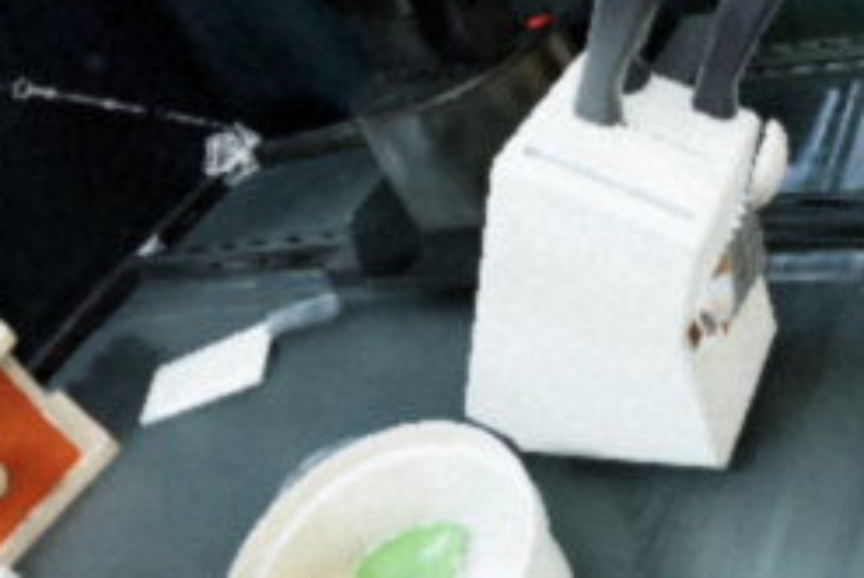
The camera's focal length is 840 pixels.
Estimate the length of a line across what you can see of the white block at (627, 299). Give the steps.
Actual size ≈ 13.9 cm
Edges: (610, 458), (653, 74)
Size in pixels = sqrt((653 - 610)^2 + (458 - 74)^2) = 386 px
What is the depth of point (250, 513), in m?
0.399
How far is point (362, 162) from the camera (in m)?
0.694
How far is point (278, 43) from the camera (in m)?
0.713
